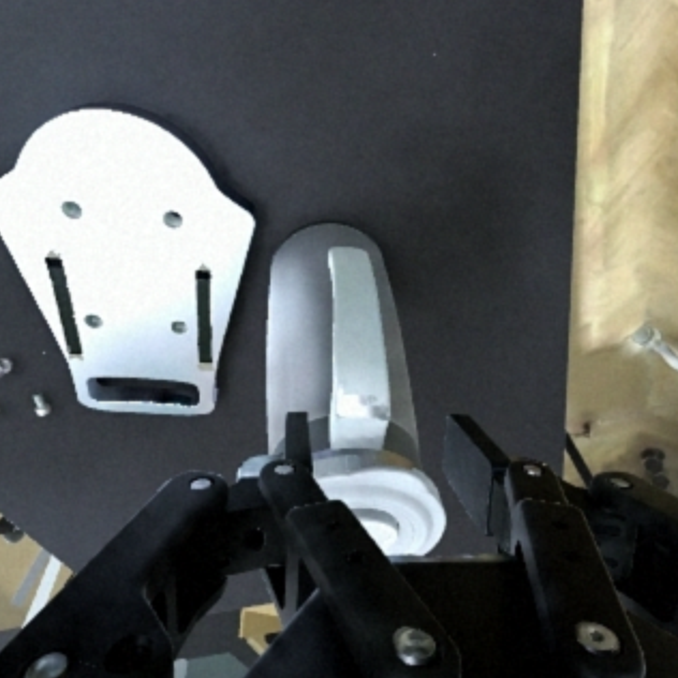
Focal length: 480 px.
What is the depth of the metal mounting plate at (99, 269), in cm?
39.5
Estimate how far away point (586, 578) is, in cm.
7.8
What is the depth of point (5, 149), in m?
0.34
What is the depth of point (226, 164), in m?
0.35
